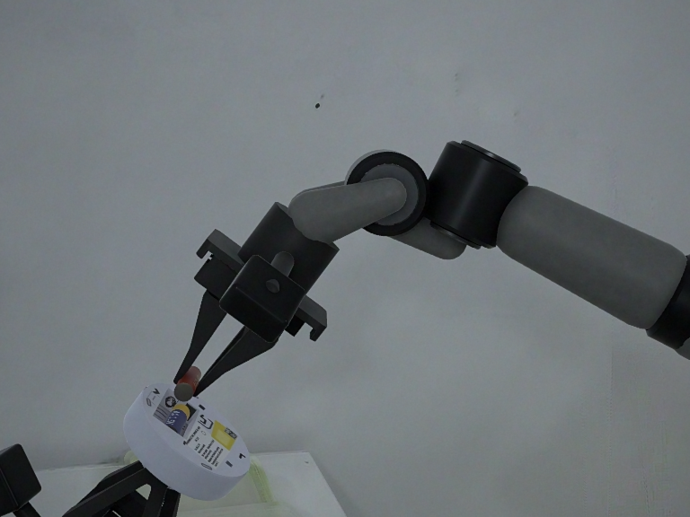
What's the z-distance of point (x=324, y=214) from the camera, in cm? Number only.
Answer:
68.2
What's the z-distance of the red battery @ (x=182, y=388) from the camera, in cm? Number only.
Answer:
70.5
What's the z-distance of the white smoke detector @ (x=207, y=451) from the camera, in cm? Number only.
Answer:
72.2
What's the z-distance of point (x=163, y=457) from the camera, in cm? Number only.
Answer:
69.6
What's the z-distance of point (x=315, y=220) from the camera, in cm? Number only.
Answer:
68.4
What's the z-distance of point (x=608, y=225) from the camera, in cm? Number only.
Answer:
68.6
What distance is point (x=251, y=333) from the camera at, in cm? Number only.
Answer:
69.3
